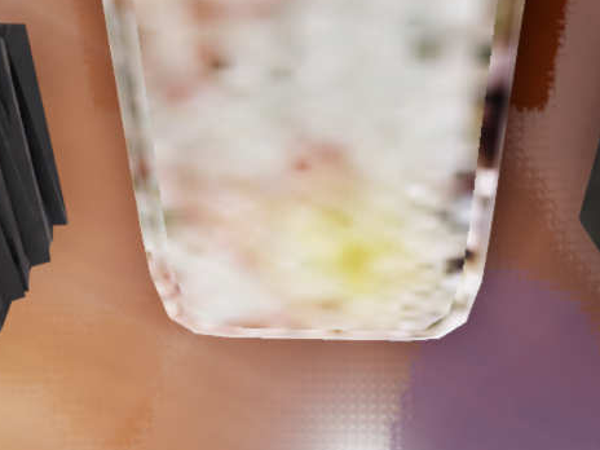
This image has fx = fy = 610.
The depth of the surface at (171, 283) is 0.10m.
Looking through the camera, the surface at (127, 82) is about 0.08m away.
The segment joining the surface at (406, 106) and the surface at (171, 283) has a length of 0.05m.
